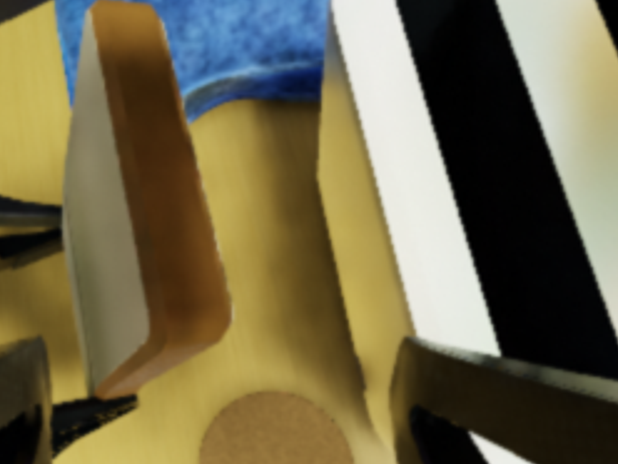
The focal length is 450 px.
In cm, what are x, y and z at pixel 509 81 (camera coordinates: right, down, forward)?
(5.9, -4.7, 17.9)

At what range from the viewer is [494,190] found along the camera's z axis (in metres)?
0.204

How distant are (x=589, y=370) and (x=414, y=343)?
11.1 centimetres

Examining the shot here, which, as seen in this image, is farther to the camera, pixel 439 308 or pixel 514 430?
pixel 439 308

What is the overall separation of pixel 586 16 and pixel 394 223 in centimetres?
8.4

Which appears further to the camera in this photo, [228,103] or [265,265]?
[228,103]

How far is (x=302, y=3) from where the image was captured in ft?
1.171

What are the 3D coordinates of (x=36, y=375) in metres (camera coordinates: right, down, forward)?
(-0.041, 0.022, 0.056)

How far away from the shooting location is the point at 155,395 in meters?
0.297

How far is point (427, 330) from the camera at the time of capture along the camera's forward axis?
0.486 ft

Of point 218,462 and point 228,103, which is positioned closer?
point 218,462

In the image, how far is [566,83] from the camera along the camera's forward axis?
169 mm

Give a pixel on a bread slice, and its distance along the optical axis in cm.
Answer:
(125, 240), 9.8 cm

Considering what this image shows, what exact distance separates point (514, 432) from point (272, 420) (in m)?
0.262

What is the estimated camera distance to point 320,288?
0.321 meters

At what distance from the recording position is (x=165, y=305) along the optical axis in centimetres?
8.8

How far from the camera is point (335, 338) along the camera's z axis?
31.1 centimetres

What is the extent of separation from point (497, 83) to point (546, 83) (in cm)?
2.1
